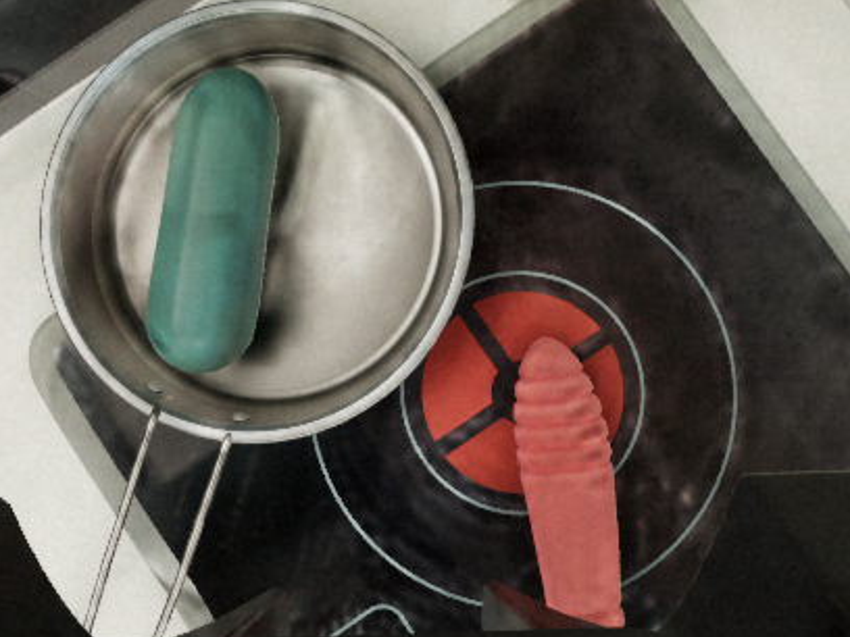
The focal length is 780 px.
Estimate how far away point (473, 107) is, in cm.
20.1
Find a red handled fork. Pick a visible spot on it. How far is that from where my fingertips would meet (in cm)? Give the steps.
Where the fingertips would meet: pixel (385, 603), depth ~ 15.1 cm
Red handled fork: pixel (559, 406), depth ~ 18.2 cm
Ahead = object depth - fingertip depth = 18.2 - 15.1 = 3.1 cm
Right of the fingertips ~ 4.1 cm
Down from the fingertips ~ -3.2 cm
Distance = sqrt(ahead**2 + right**2 + down**2) = sqrt(3.1**2 + 4.1**2 + (-3.2)**2) = 6.1 cm
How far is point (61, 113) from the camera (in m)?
0.208
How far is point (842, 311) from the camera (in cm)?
19.5
